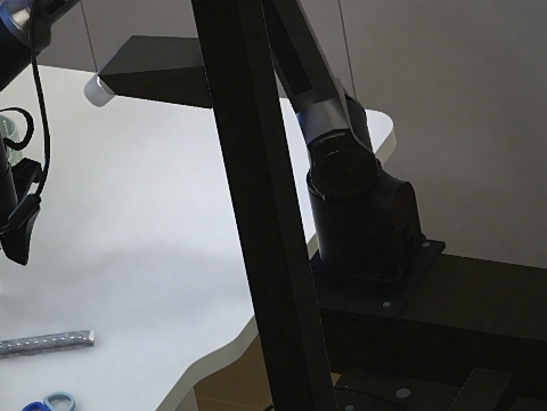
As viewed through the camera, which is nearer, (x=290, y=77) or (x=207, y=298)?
(x=290, y=77)

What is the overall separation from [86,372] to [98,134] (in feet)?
1.367

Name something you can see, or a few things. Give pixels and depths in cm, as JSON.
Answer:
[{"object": "grey tube", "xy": [82, 337], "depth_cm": 263.1}, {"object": "blue scissors", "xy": [60, 395], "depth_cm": 257.1}]

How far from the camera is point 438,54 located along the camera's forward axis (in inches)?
141.32

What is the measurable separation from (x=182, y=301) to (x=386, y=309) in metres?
0.226

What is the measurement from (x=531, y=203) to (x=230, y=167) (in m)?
1.550

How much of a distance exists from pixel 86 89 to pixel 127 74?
0.039 m

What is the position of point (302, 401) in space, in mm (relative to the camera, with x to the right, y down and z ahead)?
(24, 163, 2287)

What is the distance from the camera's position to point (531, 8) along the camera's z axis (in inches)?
137.00

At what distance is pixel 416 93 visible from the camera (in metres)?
3.644

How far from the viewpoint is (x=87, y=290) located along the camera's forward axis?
106.85 inches

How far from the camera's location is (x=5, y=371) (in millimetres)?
2626

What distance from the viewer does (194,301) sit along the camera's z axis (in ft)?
8.759

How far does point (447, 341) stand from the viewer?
254.7cm

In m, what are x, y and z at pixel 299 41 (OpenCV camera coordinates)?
(0.023, -0.146, 2.447)

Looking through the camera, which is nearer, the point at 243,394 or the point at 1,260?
the point at 1,260

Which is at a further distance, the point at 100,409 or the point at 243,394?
the point at 243,394

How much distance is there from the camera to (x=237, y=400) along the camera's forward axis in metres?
3.742
